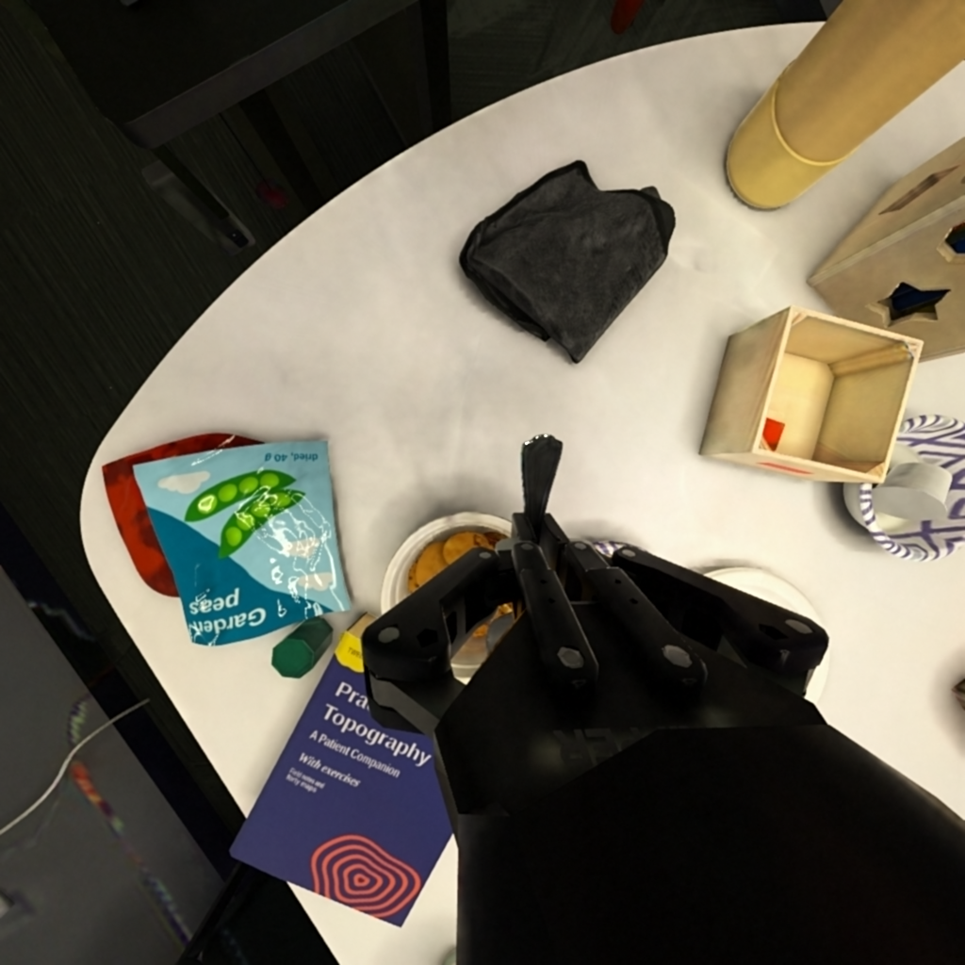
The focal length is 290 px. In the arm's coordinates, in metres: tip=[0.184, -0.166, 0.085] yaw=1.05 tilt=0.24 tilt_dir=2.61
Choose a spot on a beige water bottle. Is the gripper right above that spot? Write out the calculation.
Beige water bottle: at (856, 67)
Where the gripper would land: (501, 498)
Gap right in the image: about 0.242 m
Gap up in the image: about 0.320 m
Image right, in the arm's axes = (cos(yaw), sin(yaw)) = (cos(1.05), sin(1.05)) = (0.498, 0.867)
Image up, in the arm's axes = (-sin(yaw), cos(yaw)) = (-0.867, 0.498)
Move = gap right * image right + gap up * image up = 0.242 * (0.498, 0.867) + 0.320 * (-0.867, 0.498) = (-0.157, 0.369) m
Target = tip + move = (0.184, -0.166) + (-0.157, 0.369) = (0.027, 0.203) m
Distance to move = sqrt((-0.157)^2 + 0.369^2) = 0.401 m
Lined up (within 0.02 m)? 0.401 >= 0.02, so no
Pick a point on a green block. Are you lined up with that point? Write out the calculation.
Green block: at (286, 662)
Where the gripper would land: (501, 498)
Gap right in the image: about -0.202 m
Gap up in the image: about -0.146 m
Image right, in the arm's axes = (cos(yaw), sin(yaw)) = (cos(1.05), sin(1.05)) = (0.498, 0.867)
Image up, in the arm's axes = (-sin(yaw), cos(yaw)) = (-0.867, 0.498)
Move = gap right * image right + gap up * image up = -0.202 * (0.498, 0.867) + (-0.146) * (-0.867, 0.498) = (0.026, -0.248) m
Target = tip + move = (0.184, -0.166) + (0.026, -0.248) = (0.210, -0.414) m
Distance to move = sqrt(0.026^2 + (-0.248)^2) = 0.249 m
Lined up (within 0.02 m)? 0.249 >= 0.02, so no
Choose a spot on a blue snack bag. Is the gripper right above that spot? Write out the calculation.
Blue snack bag: at (238, 548)
Where the gripper would land: (501, 498)
Gap right in the image: about -0.238 m
Gap up in the image: about -0.039 m
Image right, in the arm's axes = (cos(yaw), sin(yaw)) = (cos(1.05), sin(1.05)) = (0.498, 0.867)
Image up, in the arm's axes = (-sin(yaw), cos(yaw)) = (-0.867, 0.498)
Move = gap right * image right + gap up * image up = -0.238 * (0.498, 0.867) + (-0.039) * (-0.867, 0.498) = (-0.085, -0.226) m
Target = tip + move = (0.184, -0.166) + (-0.085, -0.226) = (0.099, -0.392) m
Distance to move = sqrt((-0.085)^2 + (-0.226)^2) = 0.241 m
Lined up (within 0.02 m)? 0.241 >= 0.02, so no
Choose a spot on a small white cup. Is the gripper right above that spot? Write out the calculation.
Small white cup: at (911, 480)
Where the gripper would land: (501, 498)
Gap right in the image: about 0.419 m
Gap up in the image: about 0.021 m
Image right, in the arm's axes = (cos(yaw), sin(yaw)) = (cos(1.05), sin(1.05)) = (0.498, 0.867)
Image up, in the arm's axes = (-sin(yaw), cos(yaw)) = (-0.867, 0.498)
Move = gap right * image right + gap up * image up = 0.419 * (0.498, 0.867) + 0.021 * (-0.867, 0.498) = (0.190, 0.374) m
Target = tip + move = (0.184, -0.166) + (0.190, 0.374) = (0.374, 0.208) m
Distance to move = sqrt(0.190^2 + 0.374^2) = 0.419 m
Lined up (within 0.02 m)? 0.419 >= 0.02, so no
